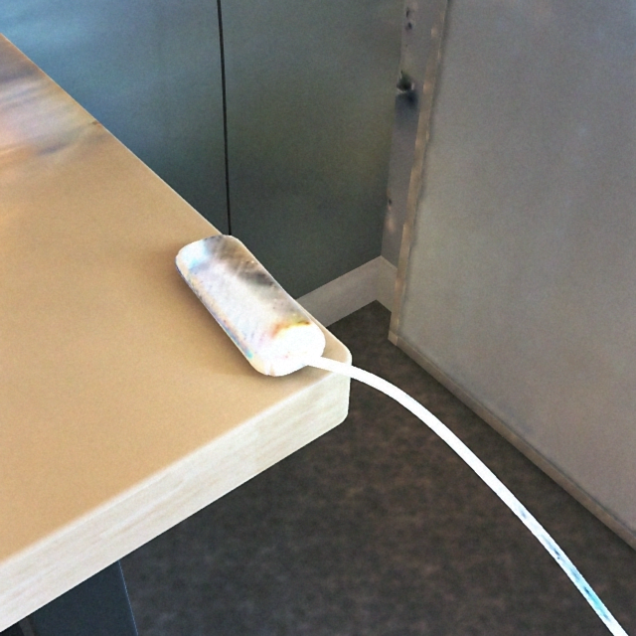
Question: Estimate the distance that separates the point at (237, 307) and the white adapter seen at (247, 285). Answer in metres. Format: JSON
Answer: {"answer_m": 0.011}

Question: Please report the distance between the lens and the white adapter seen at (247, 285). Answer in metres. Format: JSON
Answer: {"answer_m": 0.308}

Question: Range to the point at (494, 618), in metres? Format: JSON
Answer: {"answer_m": 1.172}

